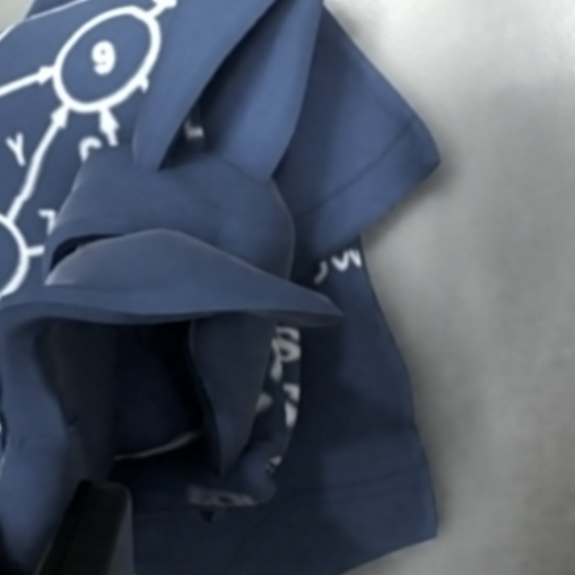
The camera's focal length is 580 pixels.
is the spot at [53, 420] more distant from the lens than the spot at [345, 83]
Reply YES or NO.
NO
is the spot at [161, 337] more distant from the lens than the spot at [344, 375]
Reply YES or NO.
NO
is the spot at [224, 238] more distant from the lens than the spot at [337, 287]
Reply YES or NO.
NO
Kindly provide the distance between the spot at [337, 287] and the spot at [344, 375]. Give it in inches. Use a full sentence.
The distance from the spot at [337, 287] to the spot at [344, 375] is 1.0 inches.
